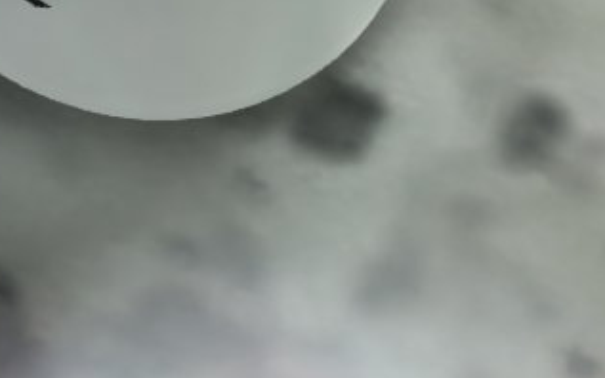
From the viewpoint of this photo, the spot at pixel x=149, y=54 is 15.7 centimeters away.
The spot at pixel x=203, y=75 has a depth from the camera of 16.3 centimeters.
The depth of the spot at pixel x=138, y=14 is 14.8 centimeters.
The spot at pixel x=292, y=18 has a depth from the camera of 15.7 centimeters.
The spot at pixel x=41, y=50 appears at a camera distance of 16.1 centimeters.
